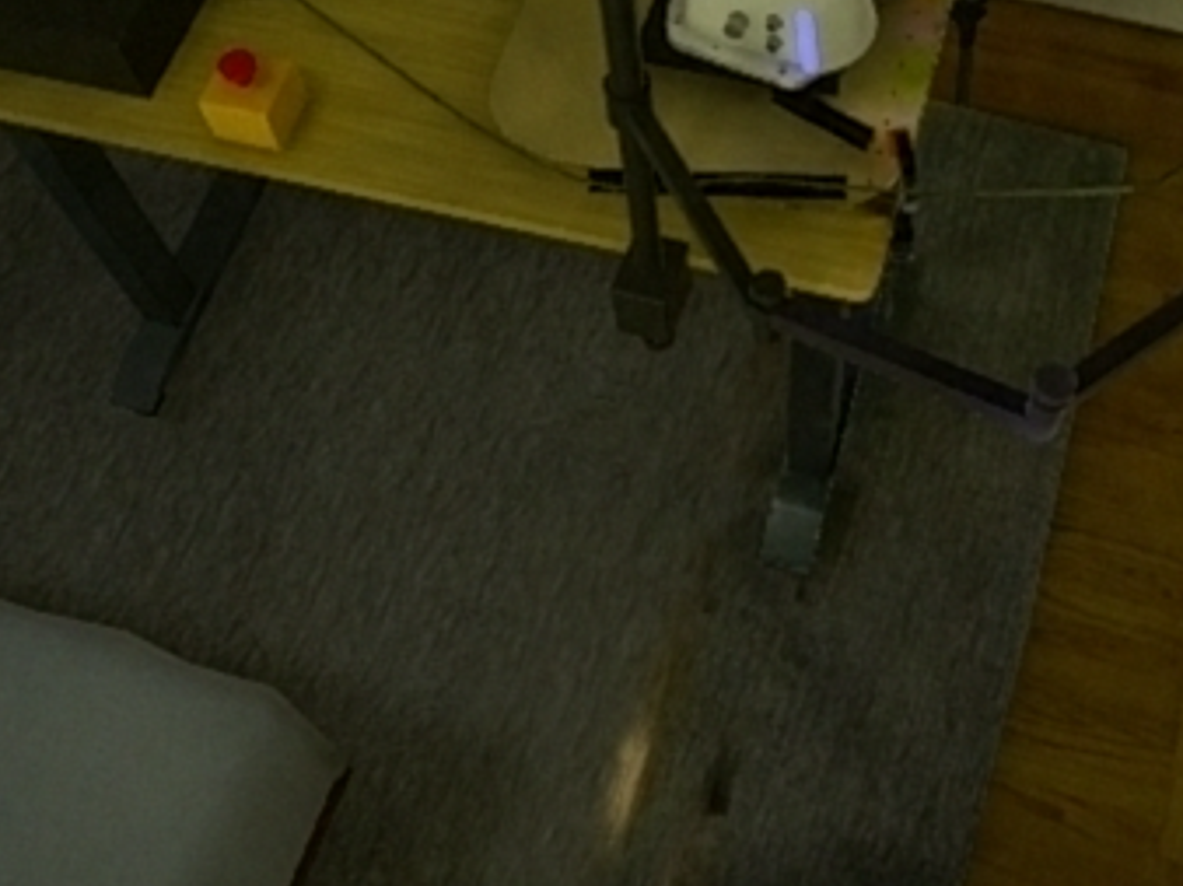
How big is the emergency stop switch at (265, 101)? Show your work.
Physical size ≈ 9.6 cm
Edge pixels: (207, 87), (300, 110)
Size in pixels = sqrt((300 - 207)^2 + (110 - 87)^2) = 96 px
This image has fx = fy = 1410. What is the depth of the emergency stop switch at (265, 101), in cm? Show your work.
Depth = focal length * physical size / size in pixels = 1410 * 9.6 / 96 = 141.0 cm
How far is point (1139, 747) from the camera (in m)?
2.00
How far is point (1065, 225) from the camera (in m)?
2.40
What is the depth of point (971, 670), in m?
2.05
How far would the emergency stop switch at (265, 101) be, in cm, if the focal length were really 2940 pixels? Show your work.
Depth = focal length * physical size / size in pixels = 2940 * 9.6 / 96 = 294.0 cm
